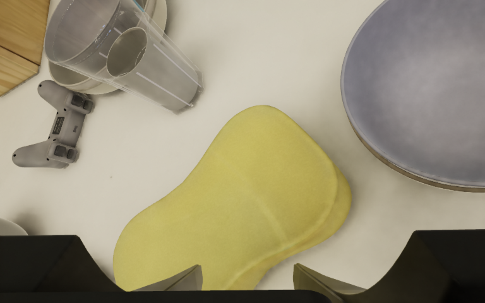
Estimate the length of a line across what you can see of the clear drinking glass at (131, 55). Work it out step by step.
Actual size: about 7.9 cm
Opposite edges: (118, 87), (148, 15)
Size in the image = sqrt((148 - 118)^2 + (87 - 15)^2) = 78 px
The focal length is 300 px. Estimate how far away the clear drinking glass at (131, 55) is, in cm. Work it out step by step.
Distance from the camera = focal length * actual size / size in the image = 300 * 7.9 / 78 = 30.4 cm
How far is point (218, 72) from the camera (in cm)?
38.5
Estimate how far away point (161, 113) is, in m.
0.413
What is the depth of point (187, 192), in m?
0.272
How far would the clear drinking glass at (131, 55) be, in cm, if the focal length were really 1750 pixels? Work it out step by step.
Distance from the camera = focal length * actual size / size in the image = 1750 * 7.9 / 78 = 177.2 cm
